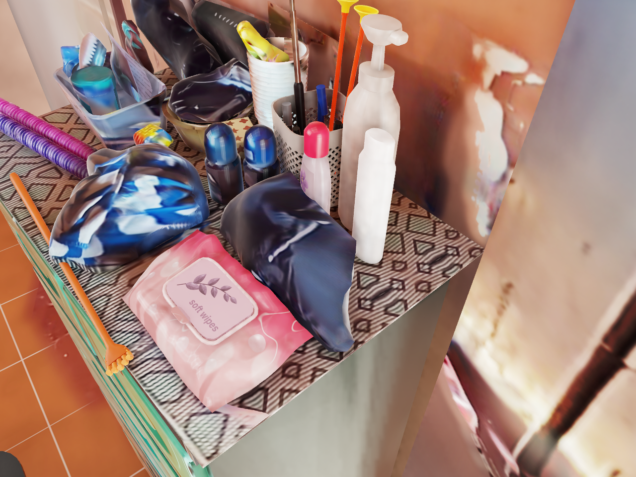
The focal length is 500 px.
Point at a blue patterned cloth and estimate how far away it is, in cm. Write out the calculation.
Location: (116, 203)
Edges: (49, 241), (191, 163)
Size in the image = sqrt((191 - 49)^2 + (241 - 163)^2) = 162 px
True size: about 18.3 cm
Distance from the camera = focal length * true size / size in the image = 500 * 18.3 / 162 = 56.5 cm
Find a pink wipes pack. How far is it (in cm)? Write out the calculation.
Location: (221, 324)
Edges: (166, 358), (255, 278)
Size in the image = sqrt((255 - 166)^2 + (358 - 278)^2) = 120 px
True size: about 11.1 cm
Distance from the camera = focal length * true size / size in the image = 500 * 11.1 / 120 = 46.2 cm
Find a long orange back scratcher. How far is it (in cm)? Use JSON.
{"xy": [119, 352], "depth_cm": 47.7}
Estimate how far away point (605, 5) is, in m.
0.26
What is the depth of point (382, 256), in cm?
56.9
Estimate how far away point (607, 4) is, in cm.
25.8
